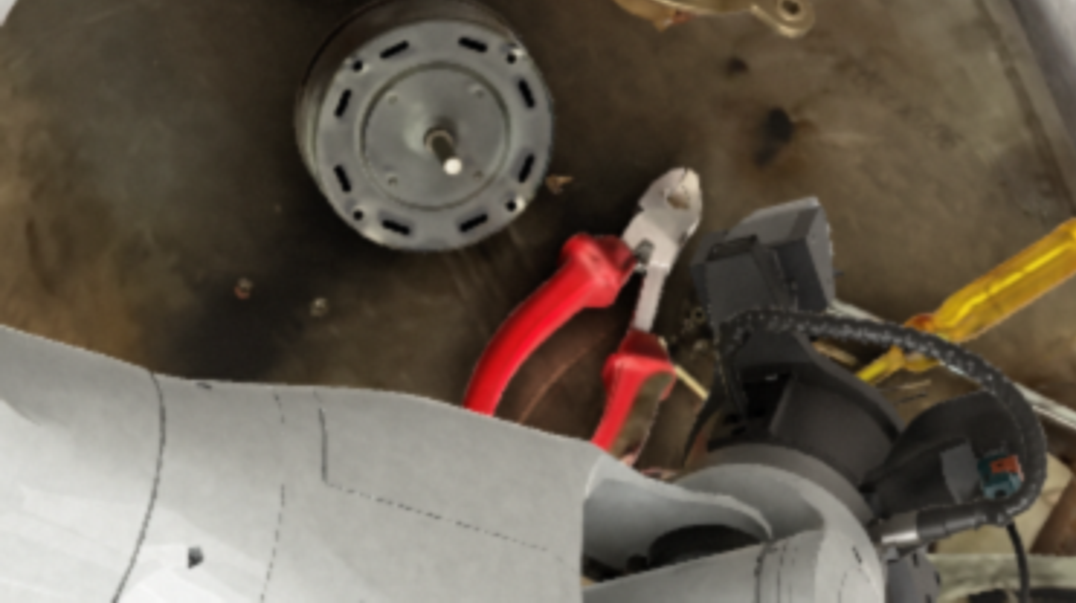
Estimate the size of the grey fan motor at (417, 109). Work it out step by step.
Physical size ≈ 9.8 cm
Opposite edges: (352, 11), (498, 230)
Size in the image = √((498 − 352)² + (230 − 11)²) = 263 px
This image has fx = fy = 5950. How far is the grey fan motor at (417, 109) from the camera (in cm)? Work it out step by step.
Distance from the camera = focal length × physical size ÷ size in the image = 5950 × 9.8 ÷ 263 = 221.7 cm
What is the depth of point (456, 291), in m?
2.236
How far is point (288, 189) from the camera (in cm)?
224.0
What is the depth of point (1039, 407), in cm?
226.4
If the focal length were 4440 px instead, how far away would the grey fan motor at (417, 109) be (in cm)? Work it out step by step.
Distance from the camera = focal length × physical size ÷ size in the image = 4440 × 9.8 ÷ 263 = 165.4 cm
